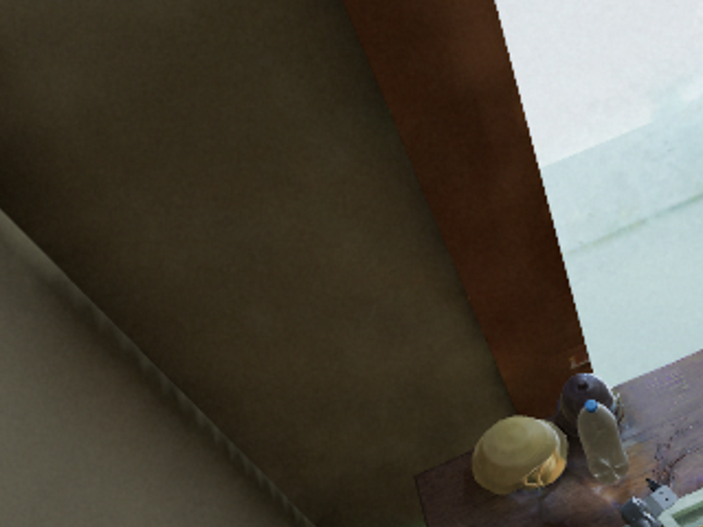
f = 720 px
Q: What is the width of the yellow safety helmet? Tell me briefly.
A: The width of the yellow safety helmet is 27 centimeters.
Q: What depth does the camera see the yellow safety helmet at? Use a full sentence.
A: The range from the camera to the yellow safety helmet is 198 centimeters.
